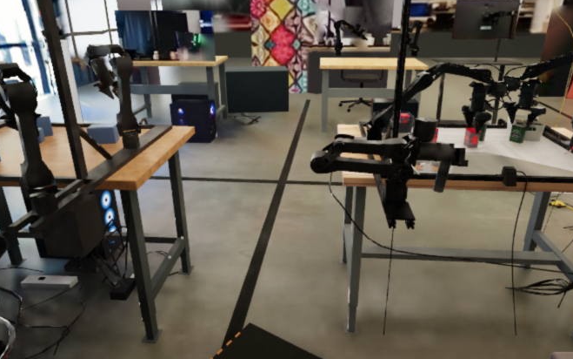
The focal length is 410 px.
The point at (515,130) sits 1.9 meters from the camera.
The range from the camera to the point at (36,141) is 1.2 meters.
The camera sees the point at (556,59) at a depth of 1.8 meters.
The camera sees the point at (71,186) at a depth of 1.4 meters.
